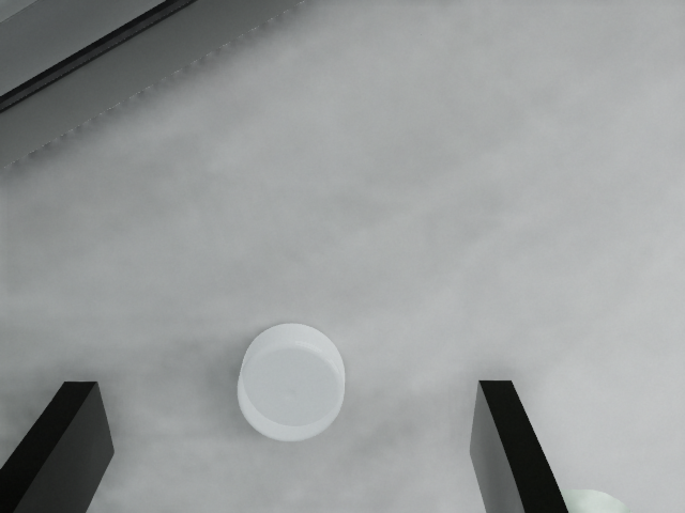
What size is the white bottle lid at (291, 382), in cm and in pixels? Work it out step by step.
Actual size: about 2.9 cm
Opposite edges: (291, 324), (291, 441)
Size in the image = 441 - 324 = 117 px
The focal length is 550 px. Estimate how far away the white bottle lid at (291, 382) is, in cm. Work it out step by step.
Distance from the camera = focal length * actual size / size in the image = 550 * 2.9 / 117 = 13.6 cm
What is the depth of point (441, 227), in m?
0.13
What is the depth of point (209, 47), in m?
0.09
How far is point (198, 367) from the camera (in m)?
0.14
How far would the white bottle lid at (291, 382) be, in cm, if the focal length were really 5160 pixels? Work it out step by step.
Distance from the camera = focal length * actual size / size in the image = 5160 * 2.9 / 117 = 127.9 cm
